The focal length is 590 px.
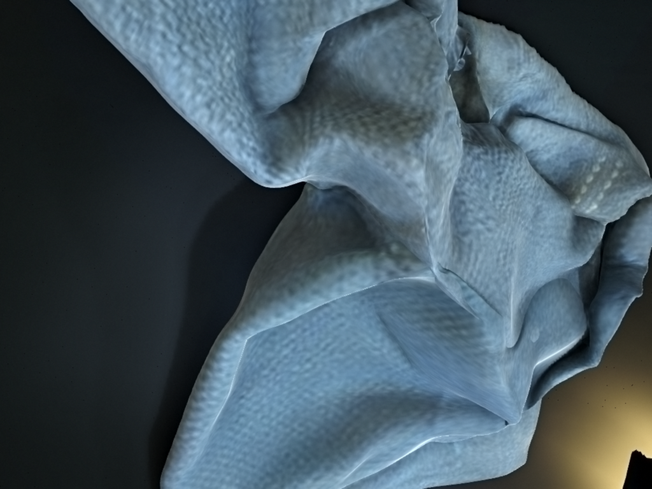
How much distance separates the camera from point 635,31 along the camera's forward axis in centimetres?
28.5

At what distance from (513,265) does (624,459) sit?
23.4cm

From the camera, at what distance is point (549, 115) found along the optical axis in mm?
277

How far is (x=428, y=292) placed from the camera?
0.241 m

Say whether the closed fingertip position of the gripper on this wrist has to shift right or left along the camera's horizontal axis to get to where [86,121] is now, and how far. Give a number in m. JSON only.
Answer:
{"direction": "left", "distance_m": 0.092}

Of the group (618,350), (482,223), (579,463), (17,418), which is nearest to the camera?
(482,223)

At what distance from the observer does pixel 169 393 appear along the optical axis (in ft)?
0.936

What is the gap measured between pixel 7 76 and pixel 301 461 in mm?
222

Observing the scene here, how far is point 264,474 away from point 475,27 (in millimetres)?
240

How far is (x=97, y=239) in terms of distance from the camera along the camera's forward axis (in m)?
0.250

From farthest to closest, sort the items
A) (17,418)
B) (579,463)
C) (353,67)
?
(579,463) → (17,418) → (353,67)

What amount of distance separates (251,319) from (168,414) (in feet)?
0.304

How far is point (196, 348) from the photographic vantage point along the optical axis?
28.0 centimetres

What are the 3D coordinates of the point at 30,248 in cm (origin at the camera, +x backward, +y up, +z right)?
(-24.3, -0.1, -12.3)

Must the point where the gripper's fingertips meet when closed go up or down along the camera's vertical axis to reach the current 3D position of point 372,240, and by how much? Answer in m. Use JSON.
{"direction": "up", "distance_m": 0.030}

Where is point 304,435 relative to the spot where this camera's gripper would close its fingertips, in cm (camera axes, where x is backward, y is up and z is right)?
(-21.5, -7.1, -0.8)

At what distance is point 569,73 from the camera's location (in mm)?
283

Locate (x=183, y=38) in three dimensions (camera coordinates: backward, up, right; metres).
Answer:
(-0.172, 0.061, -0.042)

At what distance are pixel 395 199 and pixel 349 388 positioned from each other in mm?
138

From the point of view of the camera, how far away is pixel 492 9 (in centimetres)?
26.1

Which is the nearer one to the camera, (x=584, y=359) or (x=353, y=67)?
(x=353, y=67)

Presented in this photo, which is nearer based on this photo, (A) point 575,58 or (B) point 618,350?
(A) point 575,58

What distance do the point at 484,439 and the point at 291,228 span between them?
18.0 centimetres

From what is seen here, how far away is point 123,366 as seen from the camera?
27.3cm

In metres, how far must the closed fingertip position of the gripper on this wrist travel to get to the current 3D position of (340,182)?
0.147

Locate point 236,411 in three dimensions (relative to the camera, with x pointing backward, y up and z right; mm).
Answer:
(-288, -82, -44)

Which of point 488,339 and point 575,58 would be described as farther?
point 575,58
